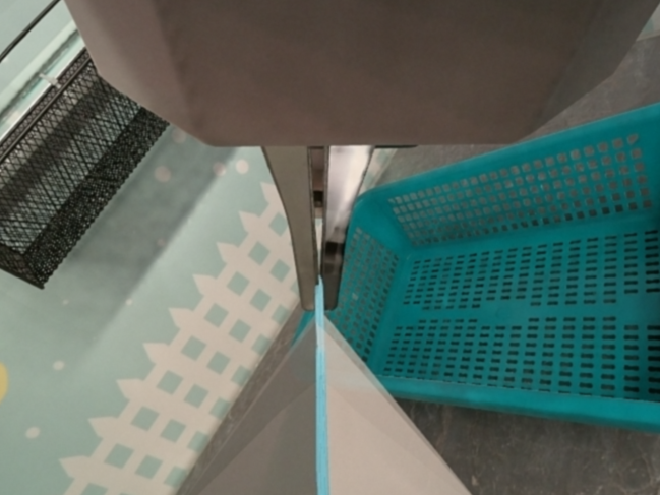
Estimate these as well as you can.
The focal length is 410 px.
Operator: So how far away from us is the black wire mesh basket near (6, 255) in this picture?
Robot: 397 mm
Operator: So how far away from us is point (210, 254) in this picture?
Robot: 620 mm
Operator: So how far away from us is point (577, 315) in this picture?
Robot: 379 mm
